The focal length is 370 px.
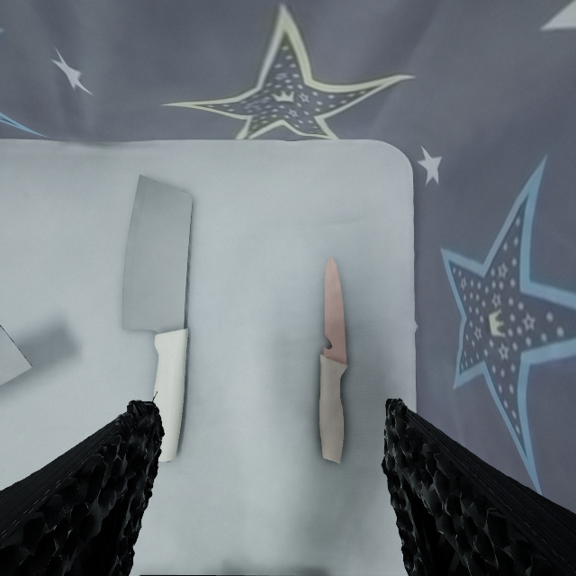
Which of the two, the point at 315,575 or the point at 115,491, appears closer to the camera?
the point at 115,491

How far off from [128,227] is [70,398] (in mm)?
182

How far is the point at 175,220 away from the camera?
1.227 ft

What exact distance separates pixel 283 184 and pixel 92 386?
0.925 feet

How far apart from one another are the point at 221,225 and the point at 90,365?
0.194 metres

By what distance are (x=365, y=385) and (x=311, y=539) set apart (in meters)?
0.164

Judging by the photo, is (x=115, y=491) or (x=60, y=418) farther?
(x=60, y=418)

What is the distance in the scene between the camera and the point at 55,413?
372 mm

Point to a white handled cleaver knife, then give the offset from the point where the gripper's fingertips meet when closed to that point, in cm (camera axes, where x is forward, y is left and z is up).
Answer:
(156, 256), offset (27.3, 12.8, 6.7)

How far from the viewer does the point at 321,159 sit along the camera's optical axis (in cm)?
38.5

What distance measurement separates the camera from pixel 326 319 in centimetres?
37.6

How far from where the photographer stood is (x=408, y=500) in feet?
0.267

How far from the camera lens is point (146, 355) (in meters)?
0.376

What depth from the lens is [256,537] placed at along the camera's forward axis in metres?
0.373

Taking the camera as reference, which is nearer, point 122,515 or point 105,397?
point 122,515

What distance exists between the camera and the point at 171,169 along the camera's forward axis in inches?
15.02

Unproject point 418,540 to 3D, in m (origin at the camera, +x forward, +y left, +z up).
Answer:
(0.077, -0.027, -0.052)

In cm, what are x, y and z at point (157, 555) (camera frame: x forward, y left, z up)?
(37.0, 13.1, -26.8)

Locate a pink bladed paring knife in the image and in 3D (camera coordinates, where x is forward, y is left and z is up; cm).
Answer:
[331, 366], at (37.1, -4.4, -7.9)
